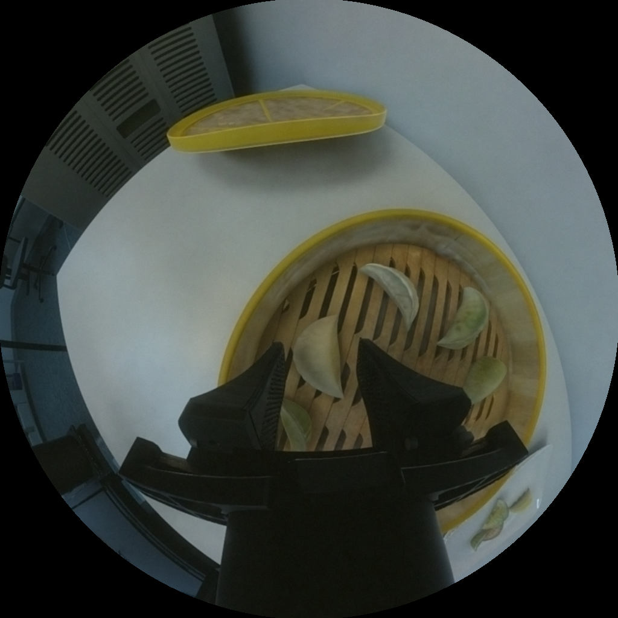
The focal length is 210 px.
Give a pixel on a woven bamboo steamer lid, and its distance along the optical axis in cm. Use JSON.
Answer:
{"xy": [321, 122], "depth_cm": 11.6}

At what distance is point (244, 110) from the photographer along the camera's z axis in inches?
8.40

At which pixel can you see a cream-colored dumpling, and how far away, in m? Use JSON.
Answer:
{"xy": [321, 334], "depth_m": 0.131}

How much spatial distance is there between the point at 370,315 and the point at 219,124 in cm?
30.4

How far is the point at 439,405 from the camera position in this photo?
0.159 ft

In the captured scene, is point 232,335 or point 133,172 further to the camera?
point 133,172

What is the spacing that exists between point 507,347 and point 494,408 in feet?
0.201

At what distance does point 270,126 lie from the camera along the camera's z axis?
11.1 centimetres

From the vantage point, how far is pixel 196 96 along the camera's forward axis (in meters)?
0.252

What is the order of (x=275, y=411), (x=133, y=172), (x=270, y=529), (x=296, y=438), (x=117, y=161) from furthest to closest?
1. (x=133, y=172)
2. (x=117, y=161)
3. (x=296, y=438)
4. (x=275, y=411)
5. (x=270, y=529)

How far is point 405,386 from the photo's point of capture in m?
0.065

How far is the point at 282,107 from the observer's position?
21.9cm

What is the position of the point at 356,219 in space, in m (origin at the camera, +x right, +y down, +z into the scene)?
(0.028, -0.051, 0.114)

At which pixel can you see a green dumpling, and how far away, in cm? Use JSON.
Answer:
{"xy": [478, 381], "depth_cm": 13.0}

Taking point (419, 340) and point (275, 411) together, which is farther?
point (419, 340)

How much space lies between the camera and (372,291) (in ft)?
0.510

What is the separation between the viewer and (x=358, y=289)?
0.511ft

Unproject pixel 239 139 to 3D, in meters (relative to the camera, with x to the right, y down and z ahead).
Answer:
(-0.052, -0.126, 0.119)

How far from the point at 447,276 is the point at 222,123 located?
1.074ft

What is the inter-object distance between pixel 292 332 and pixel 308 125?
0.509 ft
